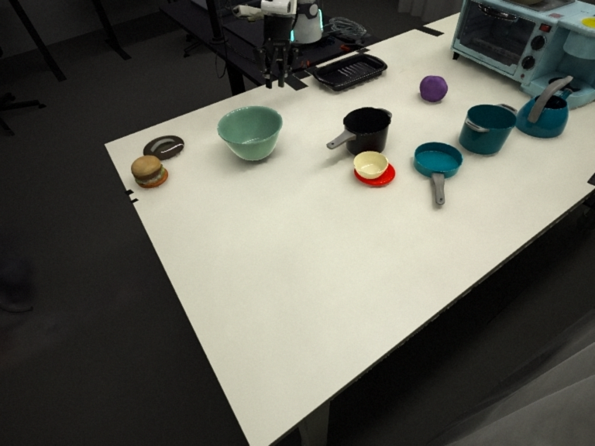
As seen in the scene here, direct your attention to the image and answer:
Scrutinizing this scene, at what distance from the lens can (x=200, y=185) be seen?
2.762ft

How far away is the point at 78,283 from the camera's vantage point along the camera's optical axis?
5.209 ft

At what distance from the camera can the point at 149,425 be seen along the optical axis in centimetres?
118.4

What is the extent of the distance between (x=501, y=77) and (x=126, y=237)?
1793mm

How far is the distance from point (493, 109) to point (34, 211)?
7.520 ft

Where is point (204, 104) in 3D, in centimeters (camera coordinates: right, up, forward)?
(-72.3, 92.2, 258.3)

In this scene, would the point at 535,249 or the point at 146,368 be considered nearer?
the point at 146,368

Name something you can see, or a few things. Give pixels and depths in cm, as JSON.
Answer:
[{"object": "green bowl", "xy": [262, 132], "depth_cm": 93.1}, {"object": "dark round lid", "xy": [160, 148], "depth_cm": 93.4}, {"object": "teal pot", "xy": [489, 139], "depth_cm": 81.3}, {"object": "teal kettle", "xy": [546, 111], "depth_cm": 85.1}, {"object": "black tray", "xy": [347, 76], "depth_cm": 115.7}, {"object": "teal frying pan", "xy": [435, 162], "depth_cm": 84.3}]

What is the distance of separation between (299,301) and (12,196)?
224.3cm

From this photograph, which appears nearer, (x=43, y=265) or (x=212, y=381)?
(x=212, y=381)

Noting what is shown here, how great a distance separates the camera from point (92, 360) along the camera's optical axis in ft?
4.413

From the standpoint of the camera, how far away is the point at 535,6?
96.8 centimetres

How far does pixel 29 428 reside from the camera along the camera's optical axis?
3.934 ft

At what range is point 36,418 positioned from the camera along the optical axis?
1219 mm

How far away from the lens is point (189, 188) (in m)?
0.837

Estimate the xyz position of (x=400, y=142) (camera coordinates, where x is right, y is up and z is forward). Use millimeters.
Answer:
(280, 218, 908)

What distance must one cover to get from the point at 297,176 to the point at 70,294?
134.9 centimetres

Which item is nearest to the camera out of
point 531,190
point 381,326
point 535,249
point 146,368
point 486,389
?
point 381,326
